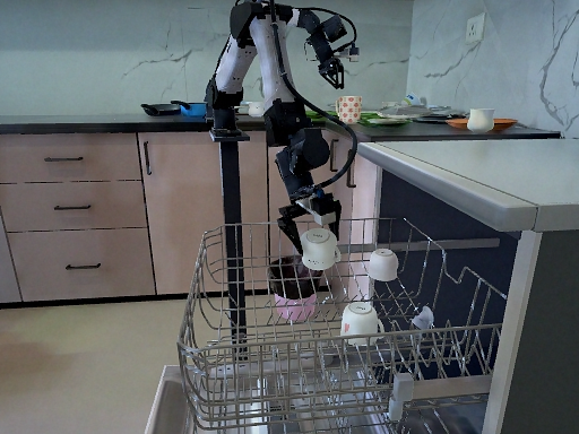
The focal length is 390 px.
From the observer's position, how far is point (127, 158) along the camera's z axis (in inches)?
62.63

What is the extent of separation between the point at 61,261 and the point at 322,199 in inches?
57.92

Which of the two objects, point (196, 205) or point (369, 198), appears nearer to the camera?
point (369, 198)

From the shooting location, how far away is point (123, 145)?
5.162 feet

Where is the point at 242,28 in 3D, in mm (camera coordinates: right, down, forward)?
(-95, -383, 793)

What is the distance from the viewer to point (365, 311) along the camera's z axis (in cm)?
73.8

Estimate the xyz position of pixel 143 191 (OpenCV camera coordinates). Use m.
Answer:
(-0.616, -0.107, 1.643)

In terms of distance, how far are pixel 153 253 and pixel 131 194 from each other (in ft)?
0.907

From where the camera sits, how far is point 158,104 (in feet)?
6.629

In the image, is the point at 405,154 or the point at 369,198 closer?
the point at 405,154

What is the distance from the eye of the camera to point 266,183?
1684 mm

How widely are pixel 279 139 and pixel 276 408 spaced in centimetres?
65.2

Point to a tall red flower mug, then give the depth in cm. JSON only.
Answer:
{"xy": [350, 116], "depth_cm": 140.1}

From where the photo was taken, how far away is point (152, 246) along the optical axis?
1.716 m

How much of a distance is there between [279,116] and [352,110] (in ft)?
2.356

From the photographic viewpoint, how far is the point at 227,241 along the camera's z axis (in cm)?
120.8

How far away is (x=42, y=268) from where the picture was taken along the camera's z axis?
1694mm

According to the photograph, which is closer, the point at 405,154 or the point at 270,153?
the point at 405,154

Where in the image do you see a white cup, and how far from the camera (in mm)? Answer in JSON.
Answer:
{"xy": [319, 251], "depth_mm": 758}
